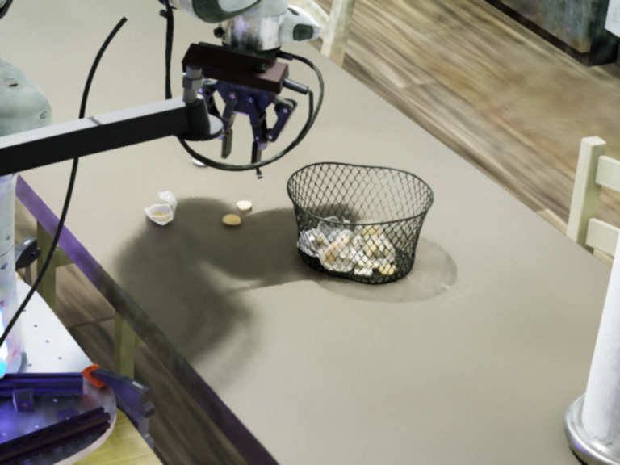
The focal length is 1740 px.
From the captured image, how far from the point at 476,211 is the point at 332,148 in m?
0.268

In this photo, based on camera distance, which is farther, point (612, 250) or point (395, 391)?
point (612, 250)

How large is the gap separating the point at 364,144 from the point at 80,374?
0.741m

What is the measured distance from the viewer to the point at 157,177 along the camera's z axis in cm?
251.4

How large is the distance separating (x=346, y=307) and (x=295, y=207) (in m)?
0.153

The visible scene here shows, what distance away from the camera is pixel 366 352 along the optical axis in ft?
7.082

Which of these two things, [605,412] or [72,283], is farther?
[72,283]

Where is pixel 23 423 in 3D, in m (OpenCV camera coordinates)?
(-0.336, 0.223, 2.033)

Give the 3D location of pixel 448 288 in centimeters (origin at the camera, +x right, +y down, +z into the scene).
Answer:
(18.4, 7.5, 230.9)

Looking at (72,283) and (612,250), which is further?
(72,283)

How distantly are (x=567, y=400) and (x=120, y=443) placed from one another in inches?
21.23

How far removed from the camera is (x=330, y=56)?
325.1 cm

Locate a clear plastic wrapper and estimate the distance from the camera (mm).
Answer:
(169, 208), 2373 mm

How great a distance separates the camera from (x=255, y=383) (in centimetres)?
208.1

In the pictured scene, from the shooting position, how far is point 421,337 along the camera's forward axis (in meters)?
2.200

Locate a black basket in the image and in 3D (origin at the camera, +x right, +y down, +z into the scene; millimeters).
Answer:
(398, 277), at (118, 60, 2315)

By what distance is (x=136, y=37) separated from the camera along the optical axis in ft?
9.654

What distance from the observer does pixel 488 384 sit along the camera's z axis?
2119 mm

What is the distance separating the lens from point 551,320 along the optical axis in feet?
7.418
